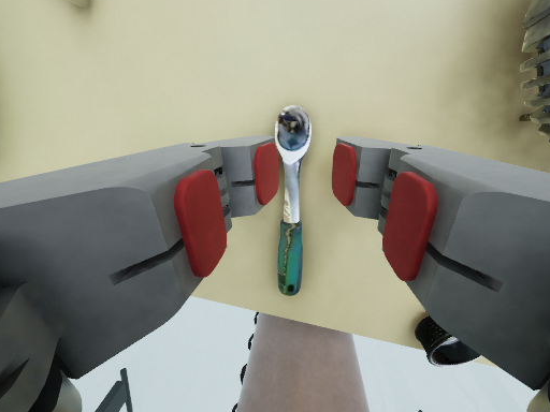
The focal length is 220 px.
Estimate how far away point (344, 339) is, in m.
0.28
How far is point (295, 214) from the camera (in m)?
0.17
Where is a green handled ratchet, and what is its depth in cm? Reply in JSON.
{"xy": [295, 130], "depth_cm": 13.1}
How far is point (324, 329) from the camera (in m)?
0.28
